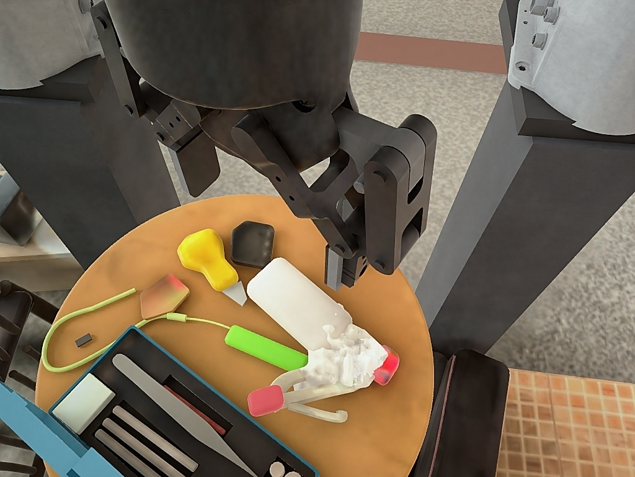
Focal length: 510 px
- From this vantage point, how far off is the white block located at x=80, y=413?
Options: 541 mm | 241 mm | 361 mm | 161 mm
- 361 mm
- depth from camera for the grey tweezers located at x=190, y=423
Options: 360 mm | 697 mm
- 360 mm
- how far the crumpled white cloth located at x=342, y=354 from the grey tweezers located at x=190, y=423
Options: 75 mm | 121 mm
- 121 mm
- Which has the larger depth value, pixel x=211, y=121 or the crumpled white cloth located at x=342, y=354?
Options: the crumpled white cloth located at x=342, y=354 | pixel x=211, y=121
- the crumpled white cloth located at x=342, y=354
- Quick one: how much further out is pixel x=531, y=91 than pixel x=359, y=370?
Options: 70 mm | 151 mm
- 151 mm
